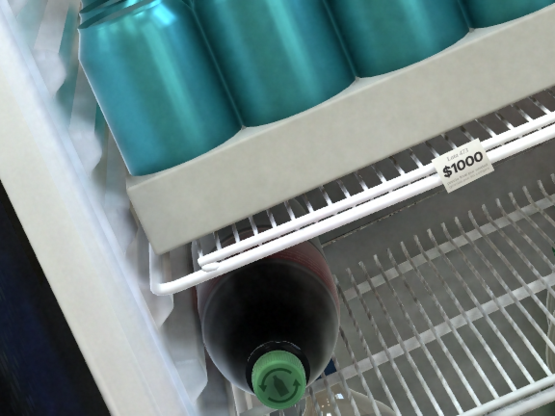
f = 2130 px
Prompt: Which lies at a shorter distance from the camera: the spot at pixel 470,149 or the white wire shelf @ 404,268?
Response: spot at pixel 470,149

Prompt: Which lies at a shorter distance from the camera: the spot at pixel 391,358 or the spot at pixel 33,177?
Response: spot at pixel 33,177

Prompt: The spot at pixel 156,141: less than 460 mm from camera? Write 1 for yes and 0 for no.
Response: 0

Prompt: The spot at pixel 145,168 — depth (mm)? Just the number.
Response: 1119

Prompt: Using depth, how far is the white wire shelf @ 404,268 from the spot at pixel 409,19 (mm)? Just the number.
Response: 358

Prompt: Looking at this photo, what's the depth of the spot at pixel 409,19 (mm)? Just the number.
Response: 1104

